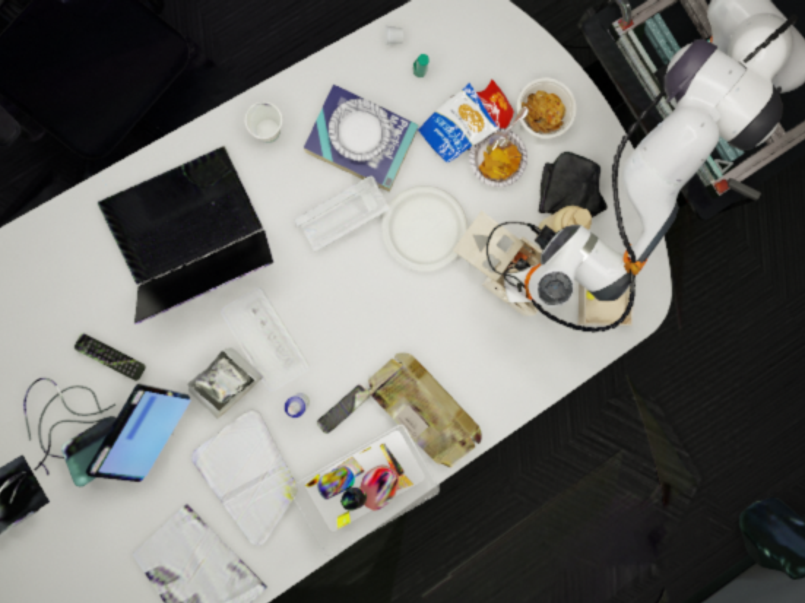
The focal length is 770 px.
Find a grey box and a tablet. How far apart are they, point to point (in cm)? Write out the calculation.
Grey box: at (212, 383), depth ≈ 182.4 cm
Tablet: at (133, 446), depth ≈ 181.6 cm
Offset in the image plane ≈ 23.7 cm
Depth offset = 182.4 − 181.6 = 0.8 cm
Total distance = √(offset in the image plane² + depth offset²) = √(23.7² + 0.8²) = 23.7 cm
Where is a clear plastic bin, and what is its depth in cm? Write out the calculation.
Location: (325, 517)
Edge pixels: (306, 522), (422, 456)
Apparent size = √((422 − 306)² + (522 − 456)²) = 133 px
Actual size ≈ 32.8 cm
Depth = focal length × actual size ÷ apparent size = 770 × 32.8 ÷ 133 = 189.9 cm
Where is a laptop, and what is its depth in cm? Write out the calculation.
Location: (154, 234)
Edge pixels: (124, 259), (252, 203)
Apparent size = √((252 − 124)² + (259 − 203)²) = 140 px
Actual size ≈ 34.9 cm
Depth = focal length × actual size ÷ apparent size = 770 × 34.9 ÷ 140 = 191.9 cm
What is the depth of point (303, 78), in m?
1.967
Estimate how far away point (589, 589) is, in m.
2.825
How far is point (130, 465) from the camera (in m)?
1.830
